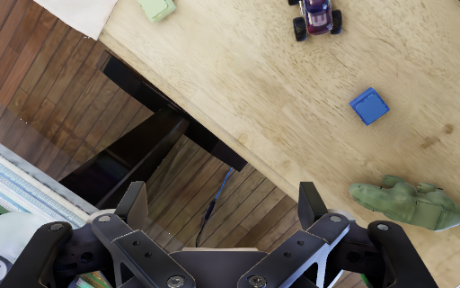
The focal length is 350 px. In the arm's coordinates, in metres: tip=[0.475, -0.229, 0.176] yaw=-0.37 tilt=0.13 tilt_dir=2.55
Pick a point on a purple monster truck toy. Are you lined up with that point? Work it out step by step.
Purple monster truck toy: at (323, 17)
Going straight down, the gripper lands at: (252, 102)
Error right in the picture ~ 0.076 m
Error up in the picture ~ 0.100 m
Picture right, in the arm's axes = (cos(yaw), sin(yaw)) = (cos(-0.37), sin(-0.37)) = (0.932, -0.362)
Picture up, in the arm's axes = (-sin(yaw), cos(yaw)) = (0.362, 0.932)
Move = error right * picture right + error up * picture up = 0.076 * (0.932, -0.362) + 0.100 * (0.362, 0.932) = (0.107, 0.066) m
New position = tip + move = (0.475, -0.229) + (0.107, 0.066) = (0.582, -0.163) m
Length of the move = sqrt(0.107**2 + 0.066**2) = 0.126 m
Lined up (within 0.02 m)? 0.126 >= 0.02, so no
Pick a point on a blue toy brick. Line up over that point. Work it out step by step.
Blue toy brick: at (370, 112)
Going straight down, the gripper lands at: (252, 102)
Error right in the picture ~ 0.140 m
Error up in the picture ~ -0.005 m
Picture right, in the arm's axes = (cos(yaw), sin(yaw)) = (cos(-0.37), sin(-0.37)) = (0.932, -0.362)
Picture up, in the arm's axes = (-sin(yaw), cos(yaw)) = (0.362, 0.932)
Move = error right * picture right + error up * picture up = 0.140 * (0.932, -0.362) + (-0.005) * (0.362, 0.932) = (0.129, -0.055) m
New position = tip + move = (0.475, -0.229) + (0.129, -0.055) = (0.604, -0.284) m
Length of the move = sqrt(0.129**2 + (-0.055)**2) = 0.140 m
Already lined up (within 0.02 m)? 0.140 >= 0.02, so no
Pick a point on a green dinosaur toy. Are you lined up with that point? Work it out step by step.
Green dinosaur toy: at (393, 202)
Going straight down, the gripper lands at: (252, 102)
Error right in the picture ~ 0.172 m
Error up in the picture ~ -0.106 m
Picture right, in the arm's axes = (cos(yaw), sin(yaw)) = (cos(-0.37), sin(-0.37)) = (0.932, -0.362)
Picture up, in the arm's axes = (-sin(yaw), cos(yaw)) = (0.362, 0.932)
Move = error right * picture right + error up * picture up = 0.172 * (0.932, -0.362) + (-0.106) * (0.362, 0.932) = (0.122, -0.161) m
New position = tip + move = (0.475, -0.229) + (0.122, -0.161) = (0.597, -0.390) m
Length of the move = sqrt(0.122**2 + (-0.161)**2) = 0.202 m
Lined up (within 0.02 m)? 0.202 >= 0.02, so no
